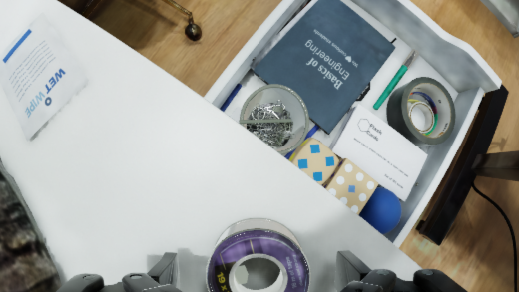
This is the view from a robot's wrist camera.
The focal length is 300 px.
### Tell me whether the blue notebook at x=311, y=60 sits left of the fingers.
Nope.

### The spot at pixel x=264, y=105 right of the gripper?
Yep.

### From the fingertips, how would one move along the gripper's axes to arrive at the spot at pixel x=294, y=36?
0.058 m right, 0.236 m up, 0.224 m forward.

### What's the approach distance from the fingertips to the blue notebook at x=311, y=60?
0.223 m.

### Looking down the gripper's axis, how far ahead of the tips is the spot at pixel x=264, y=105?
0.235 m.

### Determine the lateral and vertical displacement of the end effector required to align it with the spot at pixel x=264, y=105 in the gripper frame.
0.017 m right, 0.138 m up.

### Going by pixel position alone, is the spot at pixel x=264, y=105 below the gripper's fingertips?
Nope.

